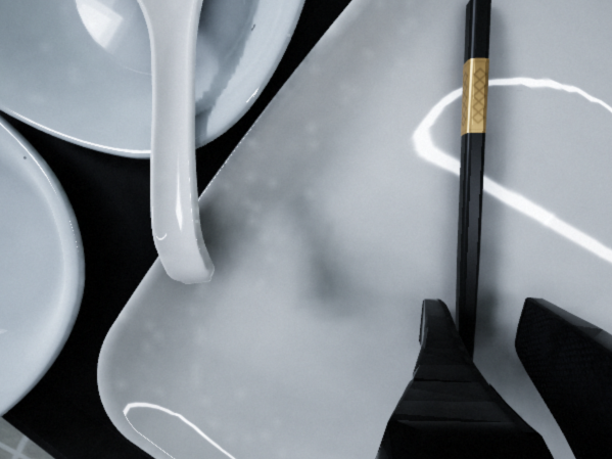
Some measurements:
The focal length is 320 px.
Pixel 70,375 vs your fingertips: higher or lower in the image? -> In the image, pixel 70,375 appears lower than the fingertips.
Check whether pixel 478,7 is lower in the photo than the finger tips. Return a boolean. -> False.
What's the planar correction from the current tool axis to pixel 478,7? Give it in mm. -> You'd go 7 mm to the left and 100 mm up.
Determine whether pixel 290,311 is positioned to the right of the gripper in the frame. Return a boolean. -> False
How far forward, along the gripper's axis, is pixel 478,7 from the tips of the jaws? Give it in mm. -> Approx. 26 mm.
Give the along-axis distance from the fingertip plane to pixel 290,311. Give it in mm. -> Estimated 11 mm.
